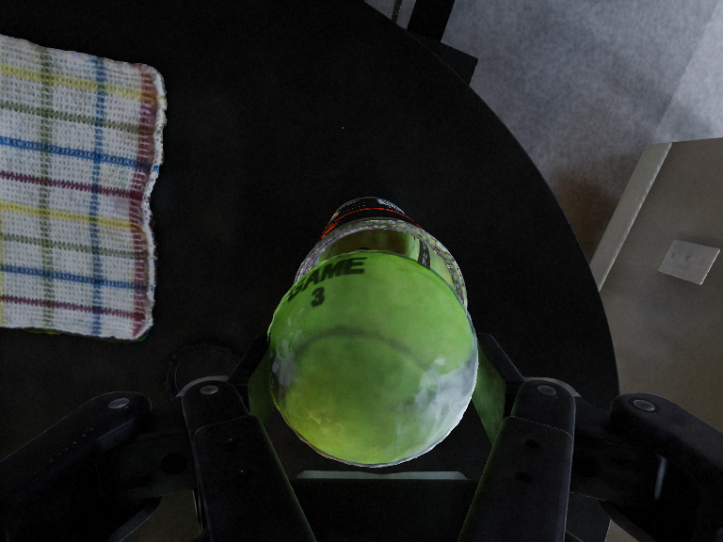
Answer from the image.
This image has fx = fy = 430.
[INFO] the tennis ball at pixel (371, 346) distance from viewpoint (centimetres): 11.2
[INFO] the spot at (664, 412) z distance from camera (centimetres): 9.1
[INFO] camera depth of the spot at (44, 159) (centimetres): 37.9
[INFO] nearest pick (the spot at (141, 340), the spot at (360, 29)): spot at (360, 29)
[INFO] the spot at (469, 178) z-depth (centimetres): 38.8
